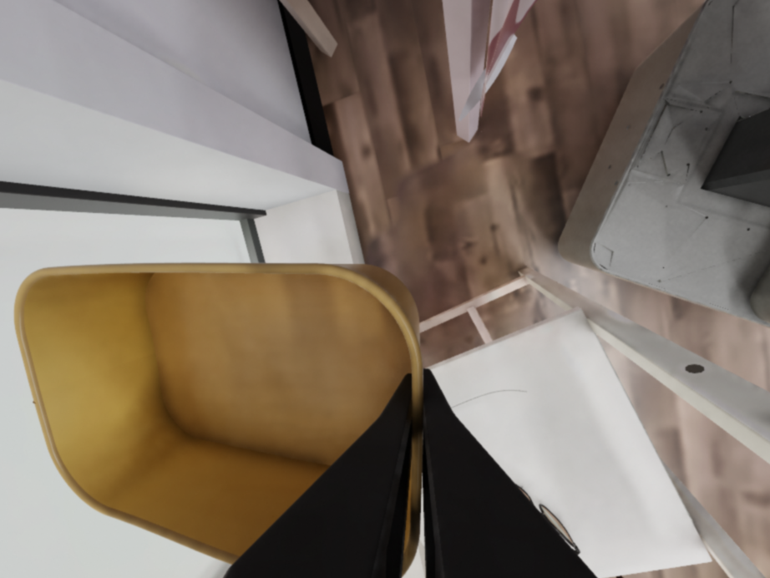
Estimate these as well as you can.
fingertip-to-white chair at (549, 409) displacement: Right: 18.8 centimeters / down: 23.9 centimeters / forward: 21.2 centimeters
